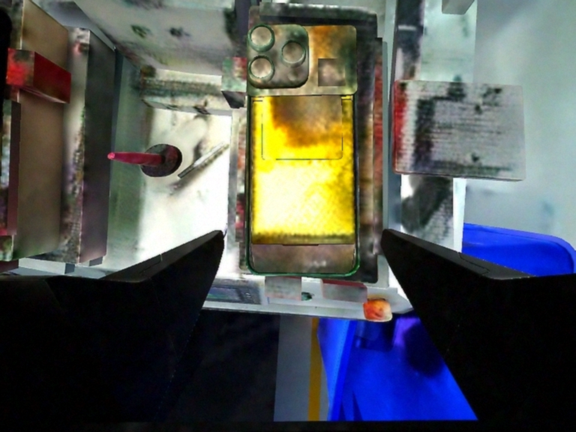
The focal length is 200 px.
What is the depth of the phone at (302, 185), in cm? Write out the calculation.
Real span: about 15.3 cm
Edge pixels: (302, 26), (302, 275)
Span in the image = 275 - 26 = 249 px
Distance from the camera = focal length * real span / span in the image = 200 * 15.3 / 249 = 12.3 cm
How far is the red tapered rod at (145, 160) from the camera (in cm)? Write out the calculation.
Real span: about 6.0 cm
Edge pixels: (117, 160), (182, 160)
Span in the image = 182 - 117 = 65 px
Distance from the camera = focal length * real span / span in the image = 200 * 6.0 / 65 = 18.5 cm
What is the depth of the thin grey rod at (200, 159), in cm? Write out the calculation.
Real span: about 5.7 cm
Edge pixels: (179, 176), (224, 142)
Span in the image = sqrt((224 - 179)^2 + (176 - 142)^2) = 56 px
Distance from the camera = focal length * real span / span in the image = 200 * 5.7 / 56 = 20.4 cm
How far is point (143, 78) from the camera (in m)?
0.199
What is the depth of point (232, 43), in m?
0.168
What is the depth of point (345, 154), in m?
0.125
